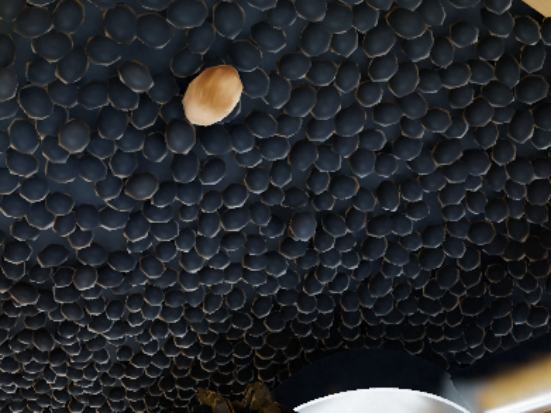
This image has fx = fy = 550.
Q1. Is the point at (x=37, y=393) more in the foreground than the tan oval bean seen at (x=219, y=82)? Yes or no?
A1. No

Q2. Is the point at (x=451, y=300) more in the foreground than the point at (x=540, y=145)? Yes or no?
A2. No

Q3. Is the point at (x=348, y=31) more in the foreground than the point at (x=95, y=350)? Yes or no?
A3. Yes

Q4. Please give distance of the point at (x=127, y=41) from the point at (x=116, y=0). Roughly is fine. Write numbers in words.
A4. One centimetre

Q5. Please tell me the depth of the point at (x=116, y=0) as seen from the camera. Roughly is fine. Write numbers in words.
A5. Eleven centimetres

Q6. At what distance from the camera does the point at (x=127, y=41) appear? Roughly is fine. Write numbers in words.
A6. Twelve centimetres

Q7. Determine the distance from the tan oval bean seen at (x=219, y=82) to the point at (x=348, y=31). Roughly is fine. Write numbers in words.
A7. Four centimetres

